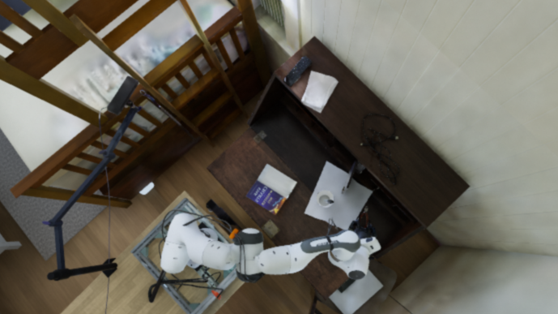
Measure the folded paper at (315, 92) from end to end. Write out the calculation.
Physical size: about 17.2 cm
Opposite edges: (309, 106), (325, 75)
Size in the image = sqrt((325 - 309)^2 + (106 - 75)^2) = 35 px
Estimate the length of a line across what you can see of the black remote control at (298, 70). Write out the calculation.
Physical size: about 16.3 cm
Opposite edges: (286, 84), (309, 58)
Size in the image = sqrt((309 - 286)^2 + (84 - 58)^2) = 35 px
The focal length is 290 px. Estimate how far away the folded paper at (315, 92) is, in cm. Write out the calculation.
Distance = focal length * physical size / size in the image = 290 * 17.2 / 35 = 142.5 cm
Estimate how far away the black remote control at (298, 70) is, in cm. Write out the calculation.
Distance = focal length * physical size / size in the image = 290 * 16.3 / 35 = 135.1 cm
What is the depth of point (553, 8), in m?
0.602
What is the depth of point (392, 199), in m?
1.424
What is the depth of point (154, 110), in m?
1.807
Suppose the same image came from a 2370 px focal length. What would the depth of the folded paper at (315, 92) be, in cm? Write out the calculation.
Distance = focal length * physical size / size in the image = 2370 * 17.2 / 35 = 1164.7 cm
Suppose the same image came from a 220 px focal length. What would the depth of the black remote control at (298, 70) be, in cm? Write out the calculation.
Distance = focal length * physical size / size in the image = 220 * 16.3 / 35 = 102.5 cm
